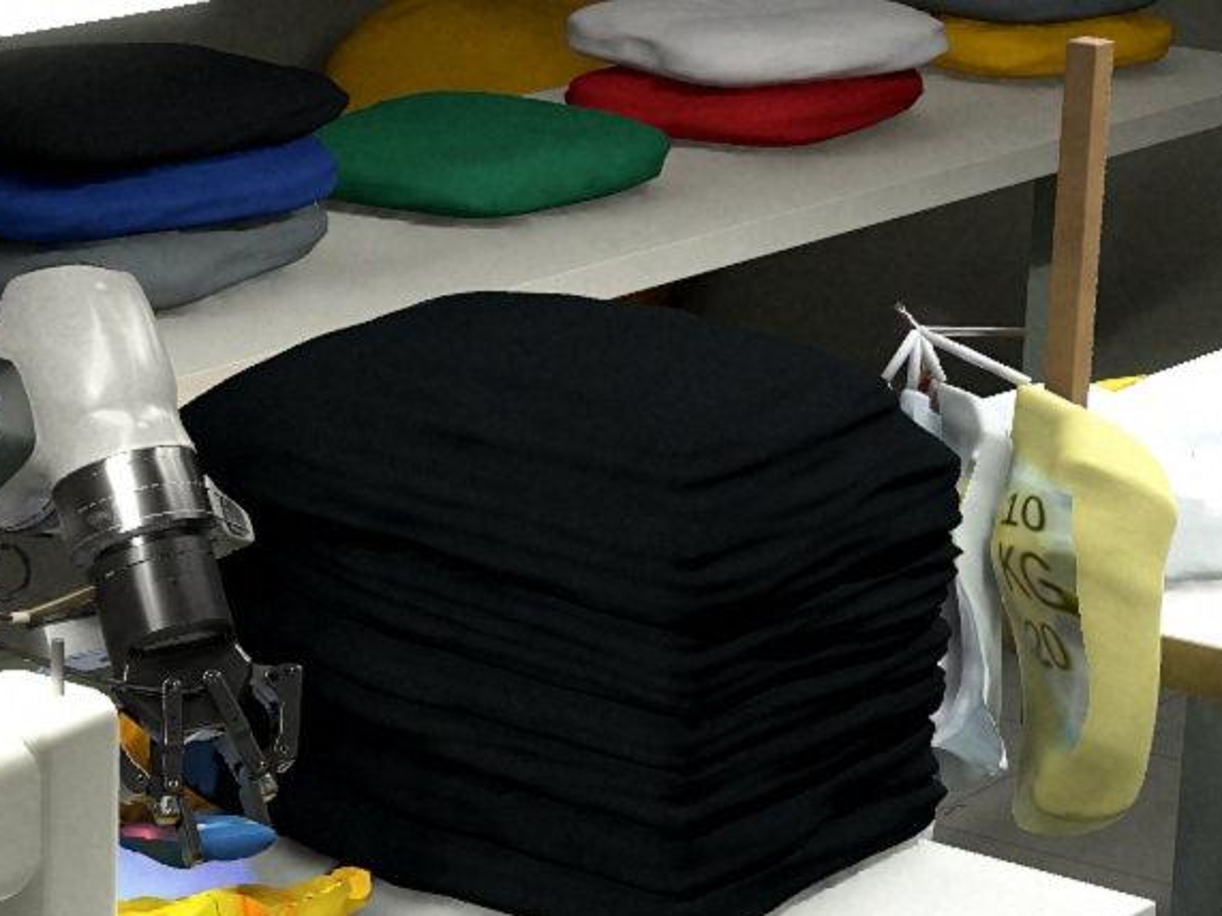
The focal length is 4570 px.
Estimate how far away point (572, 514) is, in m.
2.692
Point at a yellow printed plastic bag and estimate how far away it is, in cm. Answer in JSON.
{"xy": [1075, 750], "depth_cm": 321.7}
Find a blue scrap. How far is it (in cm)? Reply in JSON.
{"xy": [219, 844], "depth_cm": 261.3}
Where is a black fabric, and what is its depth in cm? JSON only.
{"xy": [518, 880], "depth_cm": 276.2}
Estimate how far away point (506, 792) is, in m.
2.766
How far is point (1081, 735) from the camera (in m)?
3.215
